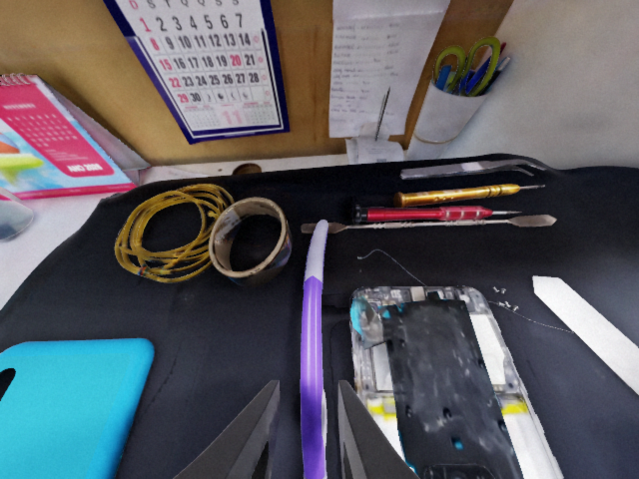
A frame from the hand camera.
The surface at (58, 180) sits 32.0 cm from the camera.
The red screwdriver at pixel (376, 215) sits 11.8 cm from the camera.
The surface at (366, 46) sits 24.8 cm from the camera.
